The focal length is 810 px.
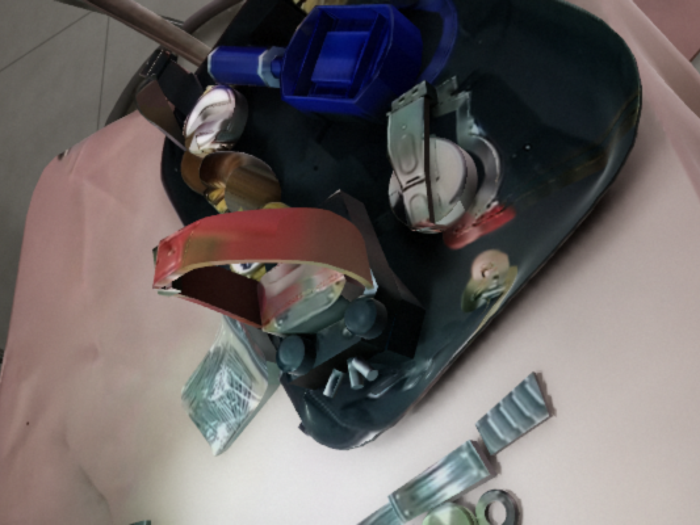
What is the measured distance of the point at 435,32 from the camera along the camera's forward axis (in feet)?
1.144

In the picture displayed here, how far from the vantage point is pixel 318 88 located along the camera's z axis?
14.28 inches

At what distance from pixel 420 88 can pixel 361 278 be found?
3.93 inches

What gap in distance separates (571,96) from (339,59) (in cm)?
10.7

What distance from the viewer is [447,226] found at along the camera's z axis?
1.017 feet

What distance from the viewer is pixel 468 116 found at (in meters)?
0.325

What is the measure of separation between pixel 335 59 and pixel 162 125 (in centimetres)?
9.4

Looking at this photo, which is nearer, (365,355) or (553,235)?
(553,235)

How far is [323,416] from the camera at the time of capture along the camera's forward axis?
0.996ft

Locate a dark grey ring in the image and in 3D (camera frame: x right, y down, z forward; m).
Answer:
(512, 505), at (0.054, 0.080, 0.266)

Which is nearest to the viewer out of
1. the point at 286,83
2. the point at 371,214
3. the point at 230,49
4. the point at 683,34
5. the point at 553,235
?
the point at 553,235

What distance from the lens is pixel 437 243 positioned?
12.45 inches

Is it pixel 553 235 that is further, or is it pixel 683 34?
pixel 683 34

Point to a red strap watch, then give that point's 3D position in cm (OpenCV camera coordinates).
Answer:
(293, 289), at (-2.0, 1.0, 29.1)

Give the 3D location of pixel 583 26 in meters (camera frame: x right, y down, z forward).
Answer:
(0.081, -0.082, 0.280)

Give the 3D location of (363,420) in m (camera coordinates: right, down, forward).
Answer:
(0.005, 0.058, 0.294)

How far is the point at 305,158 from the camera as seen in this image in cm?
37.5

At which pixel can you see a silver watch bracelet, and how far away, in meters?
[459,469], 0.278 meters

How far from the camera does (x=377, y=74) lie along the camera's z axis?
1.079ft

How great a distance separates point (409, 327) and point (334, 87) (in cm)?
11.9
